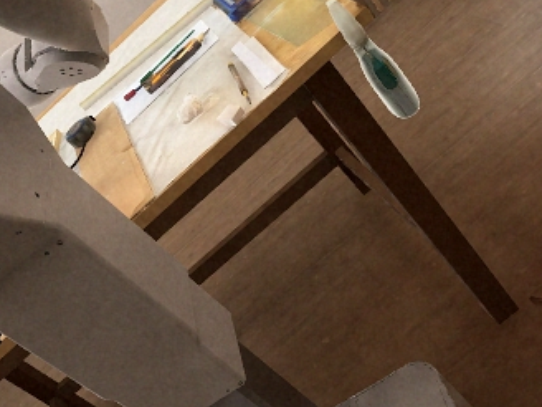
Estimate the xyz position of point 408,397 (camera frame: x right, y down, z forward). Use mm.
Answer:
(274, 392, 1421)

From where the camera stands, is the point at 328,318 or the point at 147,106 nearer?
the point at 147,106

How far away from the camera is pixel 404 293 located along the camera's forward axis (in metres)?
1.920

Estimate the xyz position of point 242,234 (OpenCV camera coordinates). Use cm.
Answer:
(-9.4, 9.8, 218.9)

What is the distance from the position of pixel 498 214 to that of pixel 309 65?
961 millimetres

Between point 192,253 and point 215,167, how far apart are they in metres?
1.419

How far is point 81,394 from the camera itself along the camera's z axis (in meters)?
2.495

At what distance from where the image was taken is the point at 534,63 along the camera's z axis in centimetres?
218.6

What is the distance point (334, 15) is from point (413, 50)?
1.584m

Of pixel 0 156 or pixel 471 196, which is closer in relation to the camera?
pixel 0 156

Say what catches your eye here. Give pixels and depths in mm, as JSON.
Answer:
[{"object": "large white sheet", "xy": [212, 38], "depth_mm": 1437}]

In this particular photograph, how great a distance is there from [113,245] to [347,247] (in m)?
1.356

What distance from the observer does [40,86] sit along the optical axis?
107.6 centimetres

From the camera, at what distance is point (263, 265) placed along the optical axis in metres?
2.342

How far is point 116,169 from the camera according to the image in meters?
1.328

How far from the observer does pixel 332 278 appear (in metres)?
2.111

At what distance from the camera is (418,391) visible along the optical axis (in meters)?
1.417

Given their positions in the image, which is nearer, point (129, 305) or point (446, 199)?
point (129, 305)
